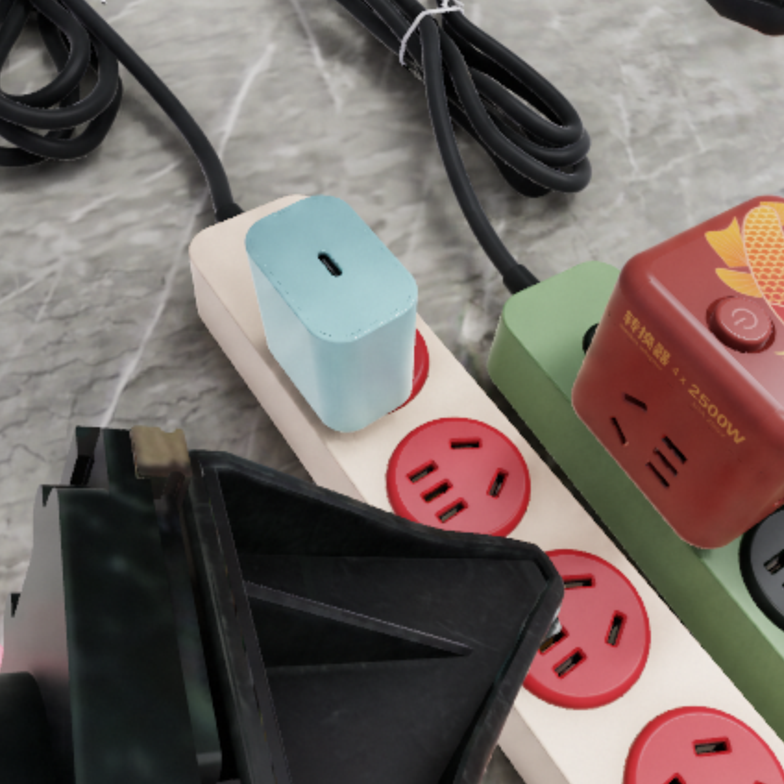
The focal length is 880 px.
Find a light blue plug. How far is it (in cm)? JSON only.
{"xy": [363, 328], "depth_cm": 19.3}
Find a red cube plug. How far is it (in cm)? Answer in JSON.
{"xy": [773, 330], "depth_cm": 18.8}
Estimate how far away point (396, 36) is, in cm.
34.7
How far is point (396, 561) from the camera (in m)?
0.156
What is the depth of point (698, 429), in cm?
19.2
